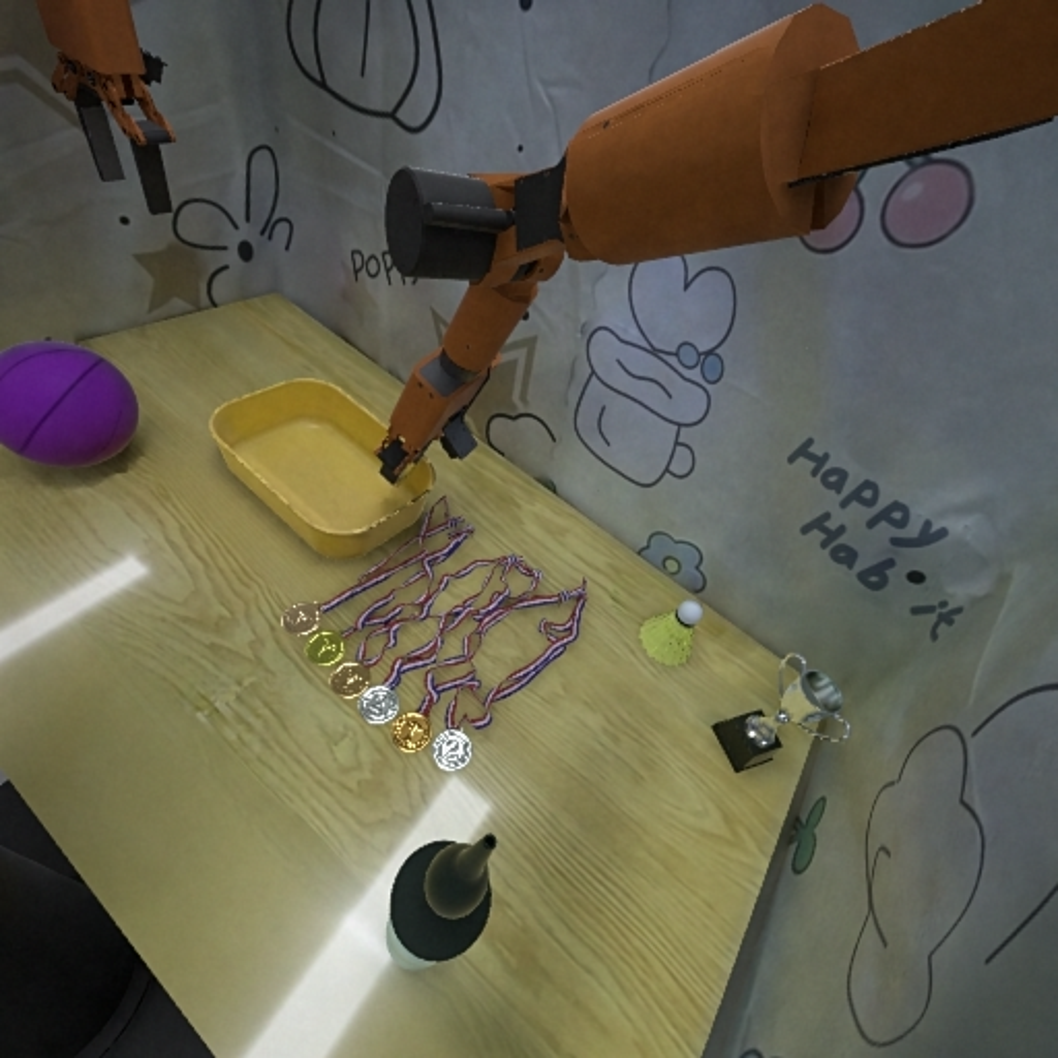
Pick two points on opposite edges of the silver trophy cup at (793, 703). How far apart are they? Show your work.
True size ≈ 13.8 cm
Opposite edges: (712, 729), (838, 690)
Apparent size = √((838 − 712)² + (729 − 690)²) = 132 px
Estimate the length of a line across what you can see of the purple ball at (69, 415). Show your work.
True size ≈ 12.4 cm
Opposite edges: (69, 343), (69, 466)
Apparent size = 466 − 343 = 123 px
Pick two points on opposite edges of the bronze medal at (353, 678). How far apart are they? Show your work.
True size ≈ 3.8 cm
Opposite edges: (330, 678), (371, 678)
Apparent size = 371 − 330 = 41 px
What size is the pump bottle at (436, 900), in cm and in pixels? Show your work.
True size ≈ 5.5 cm
Opposite edges: (391, 896), (491, 905)
Apparent size = √((491 − 391)² + (905 − 896)²) = 100 px
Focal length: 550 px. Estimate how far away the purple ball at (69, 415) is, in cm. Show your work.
Distance = focal length × true size / apparent size = 550 × 12.4 / 123 = 55.4 cm
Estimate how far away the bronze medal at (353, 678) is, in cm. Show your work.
Distance = focal length × true size / apparent size = 550 × 3.8 / 41 = 51.0 cm
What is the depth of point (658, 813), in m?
0.52
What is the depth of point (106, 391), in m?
0.56
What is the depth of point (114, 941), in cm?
54.5
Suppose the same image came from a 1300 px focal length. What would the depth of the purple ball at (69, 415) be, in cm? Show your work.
Distance = focal length × true size / apparent size = 1300 × 12.4 / 123 = 131.1 cm
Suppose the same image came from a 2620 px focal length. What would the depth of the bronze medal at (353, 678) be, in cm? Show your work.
Distance = focal length × true size / apparent size = 2620 × 3.8 / 41 = 242.8 cm
